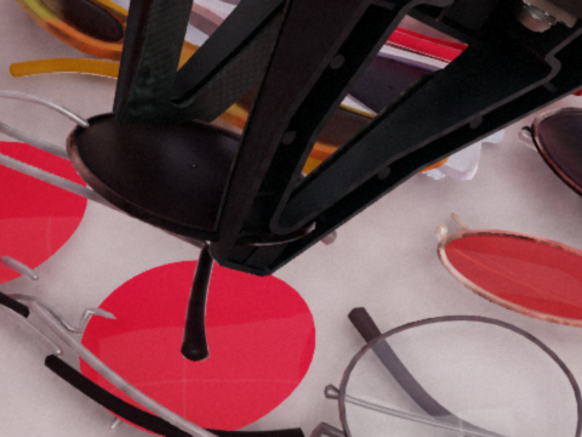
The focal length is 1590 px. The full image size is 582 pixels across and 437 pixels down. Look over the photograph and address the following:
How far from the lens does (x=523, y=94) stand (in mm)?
280

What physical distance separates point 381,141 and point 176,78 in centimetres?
5.2

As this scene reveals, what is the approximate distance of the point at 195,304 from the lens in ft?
0.94

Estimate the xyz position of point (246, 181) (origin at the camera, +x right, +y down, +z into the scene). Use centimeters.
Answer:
(-0.8, -0.6, 27.5)

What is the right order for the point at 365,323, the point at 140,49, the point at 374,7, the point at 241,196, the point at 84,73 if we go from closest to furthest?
the point at 374,7 → the point at 241,196 → the point at 140,49 → the point at 365,323 → the point at 84,73

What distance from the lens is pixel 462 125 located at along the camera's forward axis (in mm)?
283

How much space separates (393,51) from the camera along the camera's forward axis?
16.79 inches

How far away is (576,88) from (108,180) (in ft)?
0.28

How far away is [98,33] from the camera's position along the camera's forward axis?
400 mm

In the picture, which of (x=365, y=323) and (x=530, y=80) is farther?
(x=365, y=323)

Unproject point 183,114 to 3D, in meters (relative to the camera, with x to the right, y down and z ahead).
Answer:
(-0.021, -0.021, 0.314)

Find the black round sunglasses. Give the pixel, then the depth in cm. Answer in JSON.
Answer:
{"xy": [161, 160], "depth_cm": 29.9}

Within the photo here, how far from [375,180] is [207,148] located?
0.04 metres

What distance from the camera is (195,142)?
308mm

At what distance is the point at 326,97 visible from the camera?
0.874 ft

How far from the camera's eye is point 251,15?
1.040 ft

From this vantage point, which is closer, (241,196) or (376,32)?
(376,32)
